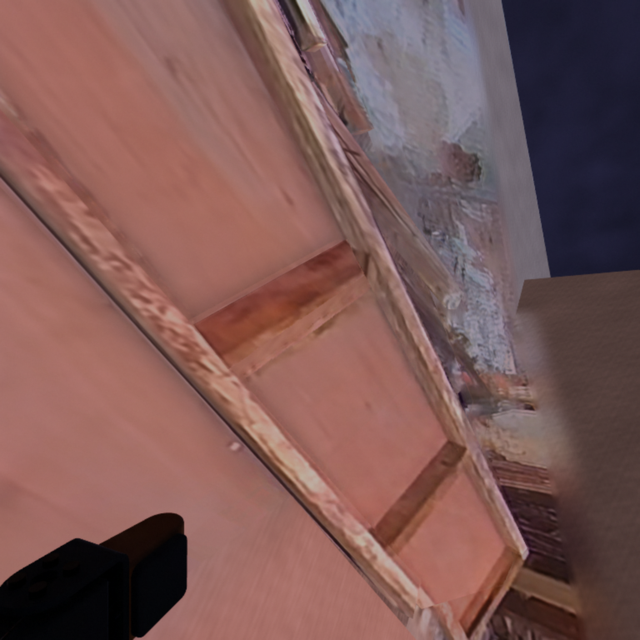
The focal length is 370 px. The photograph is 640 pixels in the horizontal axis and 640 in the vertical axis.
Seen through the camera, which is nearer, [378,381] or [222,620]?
[222,620]

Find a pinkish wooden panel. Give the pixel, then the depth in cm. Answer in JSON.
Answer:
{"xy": [340, 357], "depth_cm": 80.4}

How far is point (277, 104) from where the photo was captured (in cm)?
60.6

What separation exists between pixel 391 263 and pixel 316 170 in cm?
25.6

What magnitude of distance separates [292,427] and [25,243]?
20.67 inches

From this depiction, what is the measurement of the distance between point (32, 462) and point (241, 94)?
59.4 centimetres

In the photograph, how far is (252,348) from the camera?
620 millimetres

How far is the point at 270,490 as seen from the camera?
71.1 cm

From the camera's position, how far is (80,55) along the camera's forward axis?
0.455 meters

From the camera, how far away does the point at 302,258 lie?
0.700 metres

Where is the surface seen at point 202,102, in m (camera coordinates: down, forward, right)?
(-0.328, 0.554, -0.178)

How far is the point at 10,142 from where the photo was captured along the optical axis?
0.397 metres

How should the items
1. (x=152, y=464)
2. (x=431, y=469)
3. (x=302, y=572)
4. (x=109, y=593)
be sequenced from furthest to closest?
(x=431, y=469), (x=302, y=572), (x=152, y=464), (x=109, y=593)

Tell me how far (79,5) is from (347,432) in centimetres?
83.9

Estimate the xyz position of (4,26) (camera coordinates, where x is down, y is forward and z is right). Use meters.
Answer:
(-0.327, 0.409, -0.352)

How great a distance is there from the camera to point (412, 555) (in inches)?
42.90

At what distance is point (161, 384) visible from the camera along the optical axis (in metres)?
0.554

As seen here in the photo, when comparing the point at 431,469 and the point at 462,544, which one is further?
the point at 462,544
